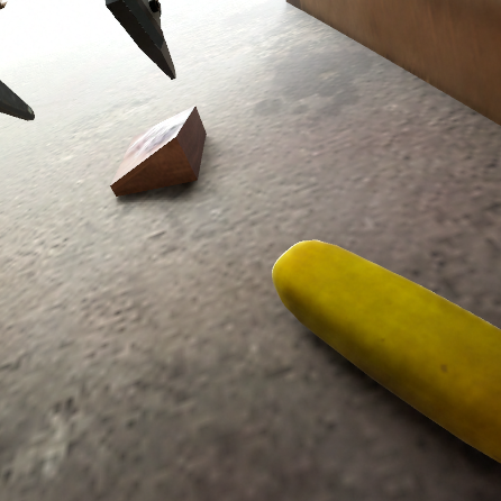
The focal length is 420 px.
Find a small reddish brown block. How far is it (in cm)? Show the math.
Location: (147, 166)
Edges: (110, 186), (205, 138)
Span in the image = sqrt((205 - 110)**2 + (186 - 138)**2) = 106 px
Physical span ~ 7.7 cm
Distance = focal length * physical span / span in the image = 420 * 7.7 / 106 = 30.5 cm
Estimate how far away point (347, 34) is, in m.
0.379
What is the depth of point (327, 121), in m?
0.290
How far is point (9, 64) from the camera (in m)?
0.668
